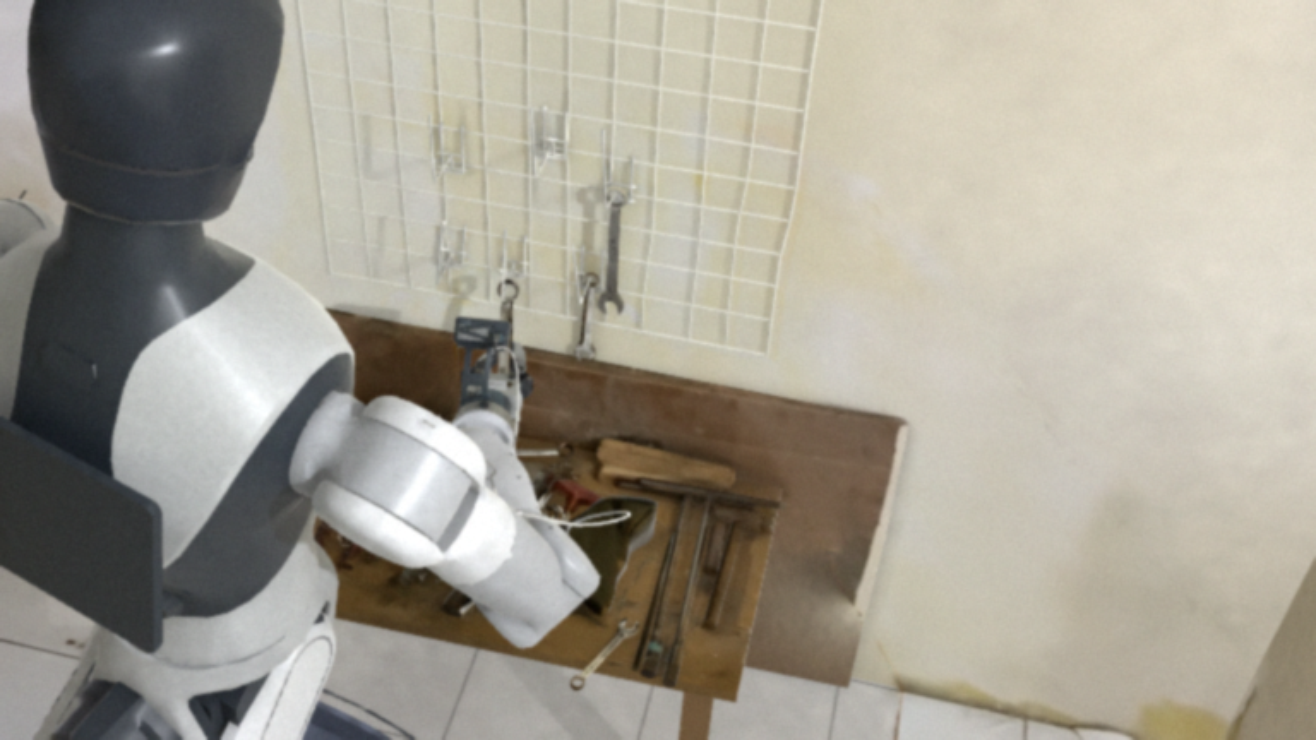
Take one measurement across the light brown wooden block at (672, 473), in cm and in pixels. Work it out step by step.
Actual span ≈ 19.6 cm
Endpoints: (596, 458), (731, 485)
Span in the image = √((731 − 596)² + (485 − 458)²) = 138 px
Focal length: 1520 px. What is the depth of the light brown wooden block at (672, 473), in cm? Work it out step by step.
Depth = focal length × actual span ÷ span in the image = 1520 × 19.6 ÷ 138 = 215.9 cm
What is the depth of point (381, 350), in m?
2.203
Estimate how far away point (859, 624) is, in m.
2.380
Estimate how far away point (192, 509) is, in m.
1.277
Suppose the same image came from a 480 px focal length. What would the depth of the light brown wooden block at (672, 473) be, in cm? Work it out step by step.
Depth = focal length × actual span ÷ span in the image = 480 × 19.6 ÷ 138 = 68.2 cm
